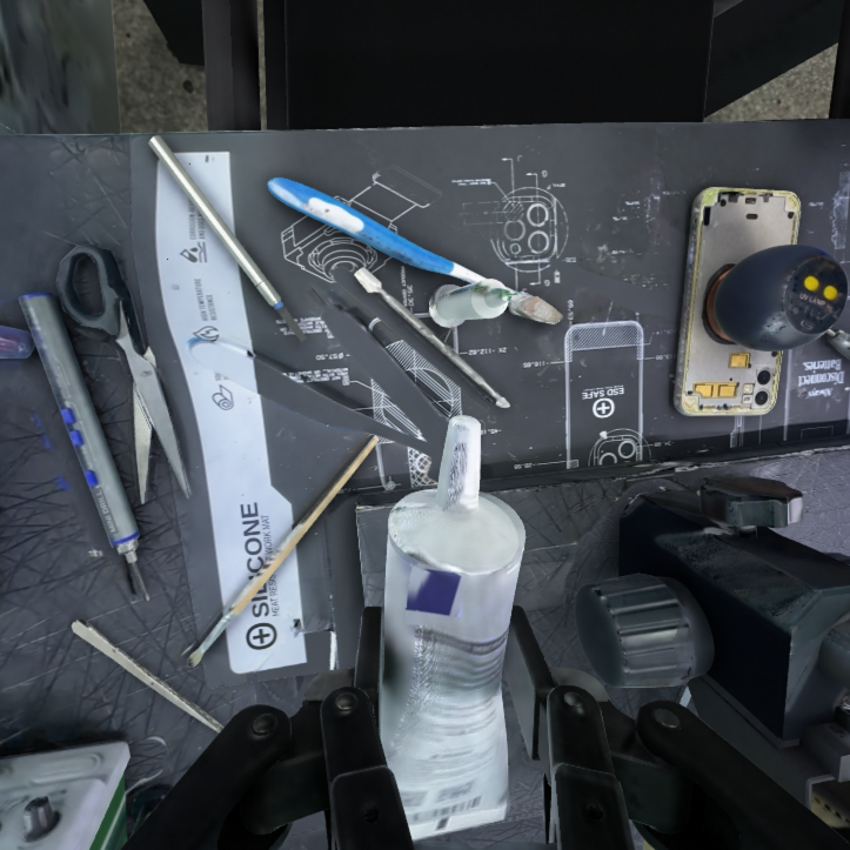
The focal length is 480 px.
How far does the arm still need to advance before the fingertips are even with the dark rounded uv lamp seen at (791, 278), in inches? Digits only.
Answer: 5
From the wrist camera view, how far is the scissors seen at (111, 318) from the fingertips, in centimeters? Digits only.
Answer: 24
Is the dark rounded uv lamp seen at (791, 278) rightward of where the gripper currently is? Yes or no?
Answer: yes
